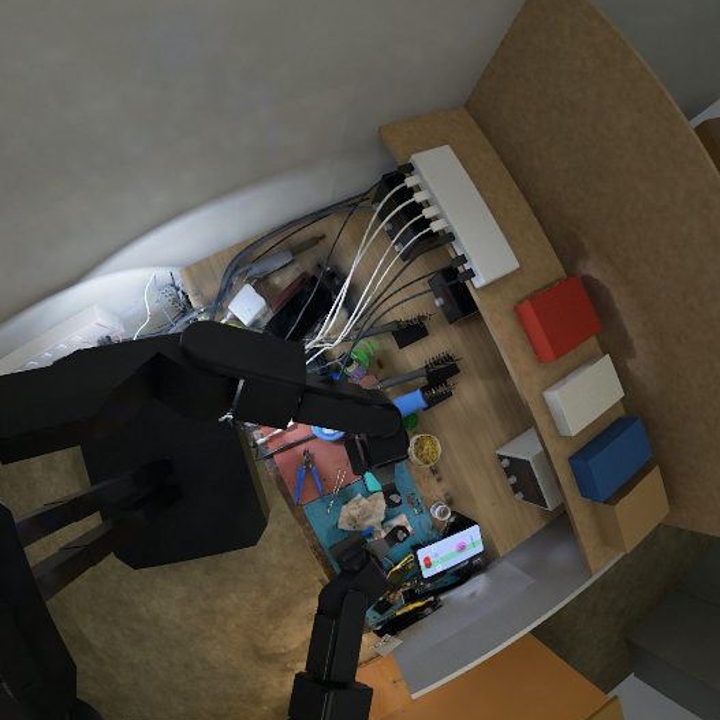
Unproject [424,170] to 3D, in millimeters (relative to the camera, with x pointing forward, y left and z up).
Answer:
(606, -103, 300)

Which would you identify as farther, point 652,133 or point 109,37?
point 652,133

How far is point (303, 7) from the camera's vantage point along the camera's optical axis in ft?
1.059

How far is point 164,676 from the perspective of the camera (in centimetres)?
139.4

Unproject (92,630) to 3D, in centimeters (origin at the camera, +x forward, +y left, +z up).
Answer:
(136.4, 123.1, -128.2)

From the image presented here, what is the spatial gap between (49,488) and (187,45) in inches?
73.31

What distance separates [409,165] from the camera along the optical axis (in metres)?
0.617

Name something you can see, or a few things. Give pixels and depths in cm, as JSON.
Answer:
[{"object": "smartphone", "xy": [454, 544], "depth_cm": 81.4}, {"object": "multi-port charger", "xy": [437, 187], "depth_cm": 60.6}, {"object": "red mat", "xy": [293, 458], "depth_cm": 81.5}]

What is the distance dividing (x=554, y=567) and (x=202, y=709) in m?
1.832

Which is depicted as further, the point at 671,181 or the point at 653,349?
the point at 653,349

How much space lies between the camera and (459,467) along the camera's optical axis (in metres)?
0.872

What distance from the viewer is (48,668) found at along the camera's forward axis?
266 millimetres

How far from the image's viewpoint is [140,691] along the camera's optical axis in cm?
135.6

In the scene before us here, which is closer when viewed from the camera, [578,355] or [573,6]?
[573,6]

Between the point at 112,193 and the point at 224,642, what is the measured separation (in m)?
1.804

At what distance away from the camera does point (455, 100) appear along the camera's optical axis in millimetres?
649

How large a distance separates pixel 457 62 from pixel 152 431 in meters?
1.372

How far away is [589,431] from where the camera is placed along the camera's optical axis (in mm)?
643
